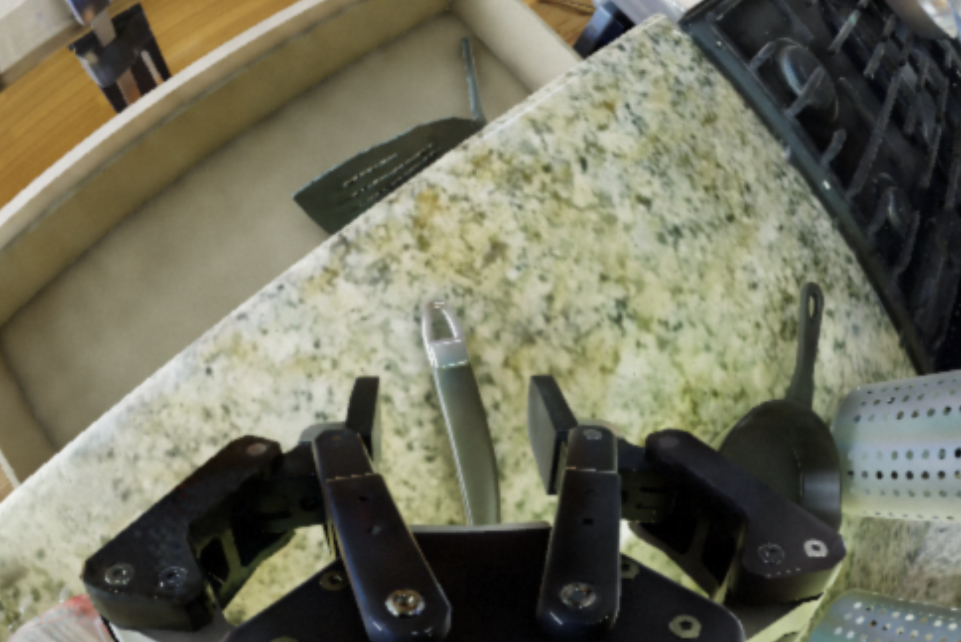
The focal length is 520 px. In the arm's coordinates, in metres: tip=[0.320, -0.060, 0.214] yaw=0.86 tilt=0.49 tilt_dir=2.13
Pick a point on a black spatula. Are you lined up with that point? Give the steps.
Black spatula: at (475, 448)
Going straight down, the gripper lands at: (404, 399)
Gap right in the picture ≈ 0.037 m
Gap up in the picture ≈ -0.028 m
Picture right, in the arm's axes = (cos(yaw), sin(yaw)) = (cos(0.86), sin(0.86)) = (0.652, 0.758)
Picture up, in the arm's axes = (-sin(yaw), cos(yaw)) = (-0.758, 0.652)
Move = gap right · picture right + gap up · picture up = 0.037 · (0.652, 0.758) + (-0.028) · (-0.758, 0.652) = (0.045, 0.010) m
Target = tip + move = (0.320, -0.060) + (0.045, 0.010) = (0.365, -0.050) m
Distance to move = √(0.045² + 0.010²) = 0.046 m
Lined up (within 0.02 m)? 0.046 ≥ 0.02, so no
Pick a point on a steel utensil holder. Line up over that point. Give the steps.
Steel utensil holder: at (848, 625)
Going straight down, the gripper lands at: (404, 399)
Gap right in the picture ≈ 0.362 m
Gap up in the picture ≈ -0.226 m
Picture right, in the arm's axes = (cos(yaw), sin(yaw)) = (cos(0.86), sin(0.86)) = (0.652, 0.758)
Picture up, in the arm's axes = (-sin(yaw), cos(yaw)) = (-0.758, 0.652)
Move = gap right · picture right + gap up · picture up = 0.362 · (0.652, 0.758) + (-0.226) · (-0.758, 0.652) = (0.407, 0.127) m
Target = tip + move = (0.320, -0.060) + (0.407, 0.127) = (0.727, 0.067) m
Distance to move = √(0.407² + 0.127²) = 0.426 m
Already lined up (within 0.02 m)? 0.426 ≥ 0.02, so no
